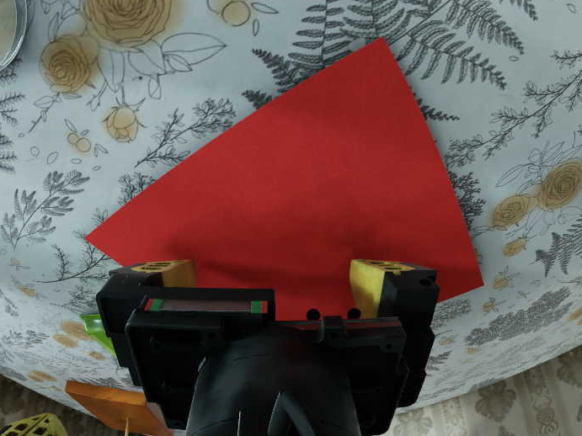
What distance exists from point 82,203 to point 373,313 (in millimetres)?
169

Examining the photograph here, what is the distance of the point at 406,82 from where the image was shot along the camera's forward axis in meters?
0.14

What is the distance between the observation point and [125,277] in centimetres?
13.2

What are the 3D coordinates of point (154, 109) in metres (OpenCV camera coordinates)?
(-0.060, -0.049, 0.145)

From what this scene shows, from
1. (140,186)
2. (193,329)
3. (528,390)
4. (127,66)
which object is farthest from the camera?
(528,390)

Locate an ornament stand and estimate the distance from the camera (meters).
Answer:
(144, 415), 0.420 meters

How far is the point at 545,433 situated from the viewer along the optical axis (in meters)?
0.36

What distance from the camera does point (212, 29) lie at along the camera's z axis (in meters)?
0.12

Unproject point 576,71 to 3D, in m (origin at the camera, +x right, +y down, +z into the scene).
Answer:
(0.146, -0.075, 0.129)

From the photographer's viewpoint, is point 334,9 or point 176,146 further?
point 176,146

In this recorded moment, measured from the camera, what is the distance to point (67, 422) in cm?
53.0

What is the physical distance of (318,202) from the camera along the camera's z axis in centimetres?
18.0

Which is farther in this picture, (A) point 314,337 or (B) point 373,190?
(B) point 373,190

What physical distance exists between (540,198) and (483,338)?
0.19 metres

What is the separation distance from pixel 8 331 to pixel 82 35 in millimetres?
355

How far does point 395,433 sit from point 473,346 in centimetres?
27.6

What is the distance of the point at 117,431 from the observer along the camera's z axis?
61.8 cm

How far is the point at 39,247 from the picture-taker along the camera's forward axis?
0.20m
